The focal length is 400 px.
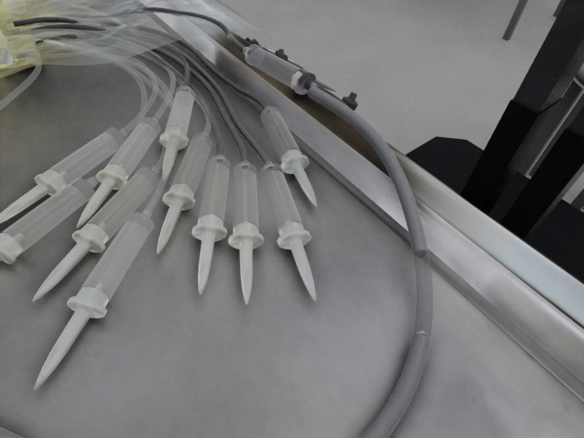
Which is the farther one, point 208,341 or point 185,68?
point 185,68

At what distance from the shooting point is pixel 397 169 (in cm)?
18.6

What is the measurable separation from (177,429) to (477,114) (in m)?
1.790

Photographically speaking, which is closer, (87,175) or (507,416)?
(507,416)

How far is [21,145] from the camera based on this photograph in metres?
0.226

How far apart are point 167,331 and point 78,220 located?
7.7 cm

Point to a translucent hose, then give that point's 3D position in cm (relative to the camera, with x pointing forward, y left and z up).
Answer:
(425, 314), at (15.5, -5.1, -3.7)

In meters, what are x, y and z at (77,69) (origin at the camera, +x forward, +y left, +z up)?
(0.278, 0.148, 0.103)

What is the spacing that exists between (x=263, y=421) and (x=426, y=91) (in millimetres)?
1831

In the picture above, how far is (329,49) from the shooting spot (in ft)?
6.407

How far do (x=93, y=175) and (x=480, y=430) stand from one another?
0.687 ft

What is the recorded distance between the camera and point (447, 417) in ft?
0.472

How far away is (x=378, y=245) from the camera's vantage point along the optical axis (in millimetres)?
192

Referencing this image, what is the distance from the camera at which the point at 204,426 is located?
0.138 m

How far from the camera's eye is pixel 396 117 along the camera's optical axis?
5.312 feet

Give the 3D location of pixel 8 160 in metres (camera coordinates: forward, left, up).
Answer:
(0.217, 0.153, 0.031)

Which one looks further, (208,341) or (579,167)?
(579,167)

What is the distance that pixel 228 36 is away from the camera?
267mm
